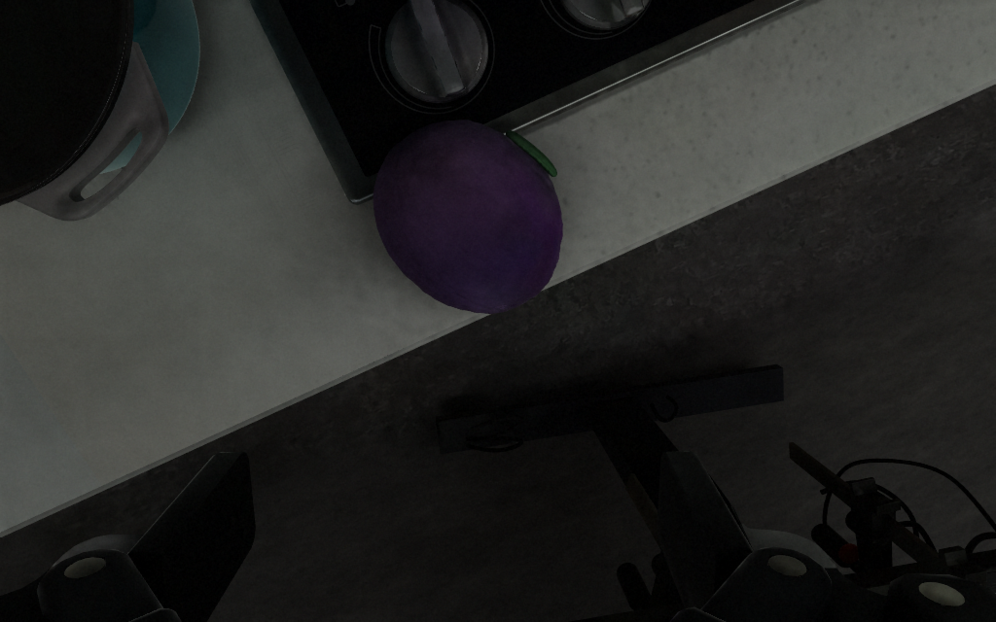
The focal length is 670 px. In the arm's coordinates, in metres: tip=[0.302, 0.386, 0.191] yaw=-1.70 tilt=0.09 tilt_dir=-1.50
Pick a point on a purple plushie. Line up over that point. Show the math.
Purple plushie: at (470, 241)
Going straight down, the gripper lands at: (448, 312)
Error right in the picture ≈ 0.007 m
Error up in the picture ≈ 0.040 m
Picture right, in the arm's axes = (cos(yaw), sin(yaw)) = (cos(-1.70), sin(-1.70)) = (-0.129, -0.992)
Picture up, in the arm's axes = (-sin(yaw), cos(yaw)) = (0.992, -0.129)
Move = error right * picture right + error up * picture up = 0.007 * (-0.129, -0.992) + 0.040 * (0.992, -0.129) = (0.039, -0.012) m
New position = tip + move = (0.302, 0.386) + (0.039, -0.012) = (0.341, 0.374) m
Length of the move = sqrt(0.039^2 + (-0.012)^2) = 0.041 m
Lined up before moving (within 0.02 m)? 0.041 >= 0.02, so no
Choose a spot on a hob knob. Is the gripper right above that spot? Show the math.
Hob knob: at (435, 60)
Going straight down, the gripper lands at: (448, 312)
Error right in the picture ≈ -0.005 m
Error up in the picture ≈ 0.106 m
Picture right, in the arm's axes = (cos(yaw), sin(yaw)) = (cos(-1.70), sin(-1.70)) = (-0.129, -0.992)
Picture up, in the arm's axes = (-sin(yaw), cos(yaw)) = (0.992, -0.129)
Move = error right * picture right + error up * picture up = -0.005 * (-0.129, -0.992) + 0.106 * (0.992, -0.129) = (0.106, -0.009) m
New position = tip + move = (0.302, 0.386) + (0.106, -0.009) = (0.408, 0.377) m
Length of the move = sqrt(0.106^2 + (-0.009)^2) = 0.106 m
Lined up (within 0.02 m)? 0.106 >= 0.02, so no
